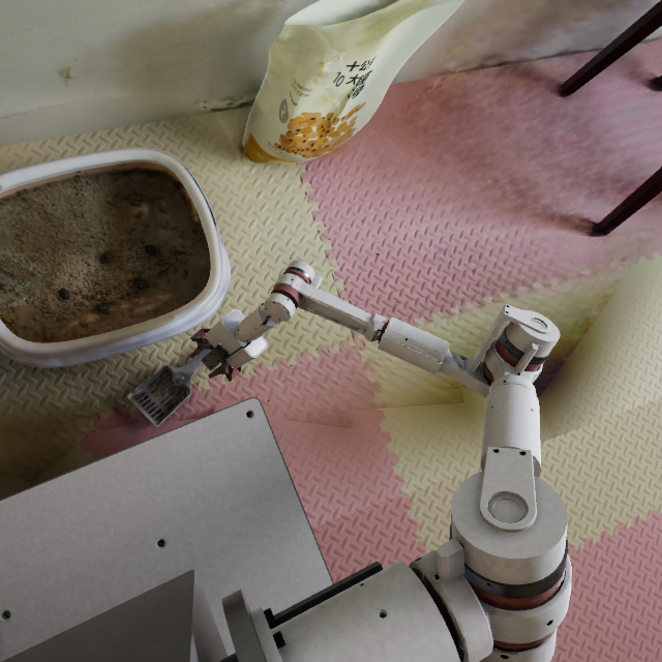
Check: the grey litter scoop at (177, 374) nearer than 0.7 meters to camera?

Nope.

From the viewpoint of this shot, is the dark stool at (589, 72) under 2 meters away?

Yep.

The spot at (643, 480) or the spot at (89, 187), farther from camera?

The spot at (643, 480).

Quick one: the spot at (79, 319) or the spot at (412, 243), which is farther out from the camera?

The spot at (412, 243).

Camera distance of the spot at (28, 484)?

1.03 meters.

